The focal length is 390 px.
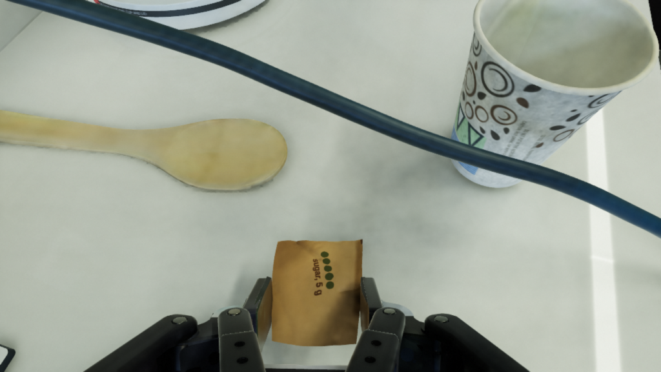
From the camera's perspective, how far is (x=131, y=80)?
0.345 m

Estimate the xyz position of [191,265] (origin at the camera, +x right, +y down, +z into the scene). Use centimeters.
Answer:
(-9.2, 5.2, 25.7)

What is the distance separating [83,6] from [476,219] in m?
0.247

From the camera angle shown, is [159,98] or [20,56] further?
[20,56]

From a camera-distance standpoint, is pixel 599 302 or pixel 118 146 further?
pixel 118 146

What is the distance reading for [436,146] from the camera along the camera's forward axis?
178mm

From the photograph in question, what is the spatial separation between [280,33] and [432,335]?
31.9 cm

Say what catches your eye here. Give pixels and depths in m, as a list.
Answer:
- power cable [299,89]: 0.170 m
- wooden spoon [246,154]: 0.297 m

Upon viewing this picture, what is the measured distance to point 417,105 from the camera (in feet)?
1.054

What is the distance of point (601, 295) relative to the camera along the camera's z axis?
23.9 cm

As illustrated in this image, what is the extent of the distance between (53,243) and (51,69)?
0.600 ft

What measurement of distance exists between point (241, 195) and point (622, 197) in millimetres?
271

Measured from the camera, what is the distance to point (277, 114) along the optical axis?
1.051ft

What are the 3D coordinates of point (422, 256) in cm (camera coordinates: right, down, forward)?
(6.1, 4.7, 25.5)

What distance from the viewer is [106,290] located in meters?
0.249

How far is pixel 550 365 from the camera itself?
0.724 ft

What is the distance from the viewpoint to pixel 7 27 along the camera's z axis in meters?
0.371

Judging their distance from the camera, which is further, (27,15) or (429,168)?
(27,15)
